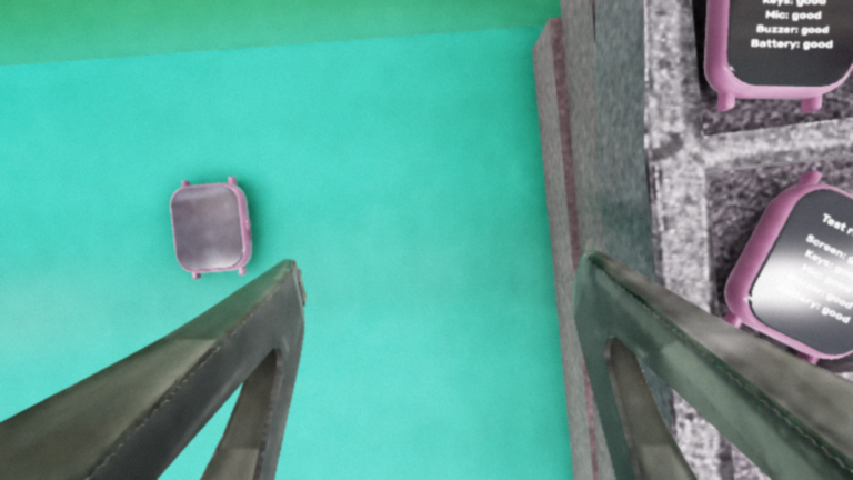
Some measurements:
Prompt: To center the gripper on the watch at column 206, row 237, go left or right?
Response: From what I can see, left.

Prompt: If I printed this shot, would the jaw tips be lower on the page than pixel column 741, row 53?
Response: Yes.

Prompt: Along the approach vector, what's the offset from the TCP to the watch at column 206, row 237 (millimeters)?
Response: That'd be 98 millimeters.

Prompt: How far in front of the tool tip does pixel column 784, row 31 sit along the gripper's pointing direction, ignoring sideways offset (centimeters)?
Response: About 5.5 centimeters, forward only.

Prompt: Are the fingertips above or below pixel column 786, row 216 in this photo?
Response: In the photo, the fingertips are below pixel column 786, row 216.

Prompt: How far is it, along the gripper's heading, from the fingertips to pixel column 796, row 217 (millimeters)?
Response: Roughly 26 millimeters.

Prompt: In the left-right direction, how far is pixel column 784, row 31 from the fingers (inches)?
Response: Looks like 3.7 inches to the right.

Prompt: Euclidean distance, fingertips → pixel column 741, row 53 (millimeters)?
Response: 104 millimeters.

